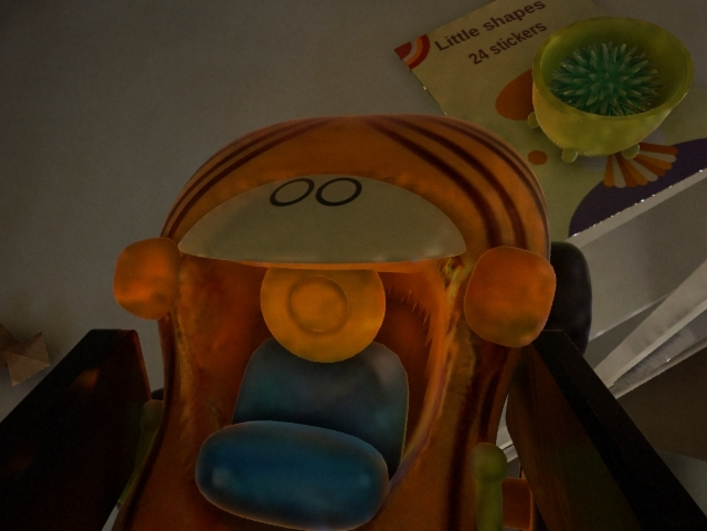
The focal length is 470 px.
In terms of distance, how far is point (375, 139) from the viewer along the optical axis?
0.290ft

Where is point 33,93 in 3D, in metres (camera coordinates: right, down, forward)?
(-0.207, -0.111, 0.307)

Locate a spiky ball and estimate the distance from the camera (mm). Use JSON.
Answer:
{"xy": [590, 89], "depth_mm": 198}

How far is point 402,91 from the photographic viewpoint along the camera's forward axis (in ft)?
0.826

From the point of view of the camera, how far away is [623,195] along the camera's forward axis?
0.655 ft

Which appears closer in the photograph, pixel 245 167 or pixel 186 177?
pixel 245 167

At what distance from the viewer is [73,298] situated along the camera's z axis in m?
0.228

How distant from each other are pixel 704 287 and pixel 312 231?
0.423m

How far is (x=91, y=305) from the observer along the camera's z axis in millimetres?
224

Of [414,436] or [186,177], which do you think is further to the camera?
[186,177]

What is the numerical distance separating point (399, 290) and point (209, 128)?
0.686 feet

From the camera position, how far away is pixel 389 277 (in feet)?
0.301

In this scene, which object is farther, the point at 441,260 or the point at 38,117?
the point at 38,117

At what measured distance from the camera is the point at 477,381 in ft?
0.234

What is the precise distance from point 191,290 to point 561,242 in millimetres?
79

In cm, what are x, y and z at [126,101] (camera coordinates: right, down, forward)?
(-13.8, -9.9, 28.7)

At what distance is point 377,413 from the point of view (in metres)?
0.078

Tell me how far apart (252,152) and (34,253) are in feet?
0.693
